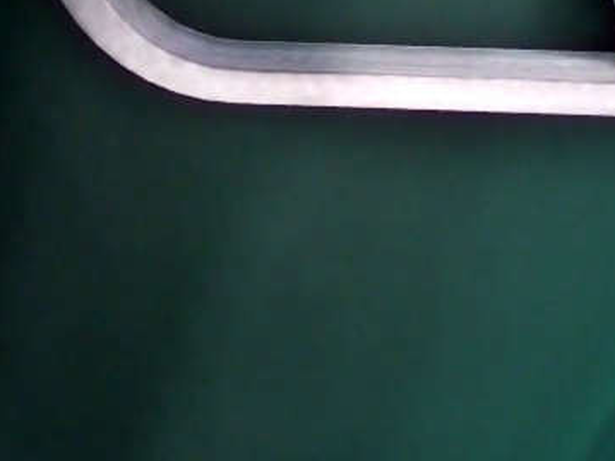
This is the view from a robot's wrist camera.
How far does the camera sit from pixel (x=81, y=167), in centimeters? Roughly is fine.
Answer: 17
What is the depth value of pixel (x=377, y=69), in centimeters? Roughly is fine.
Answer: 15
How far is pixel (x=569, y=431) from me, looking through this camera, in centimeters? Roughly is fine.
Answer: 19
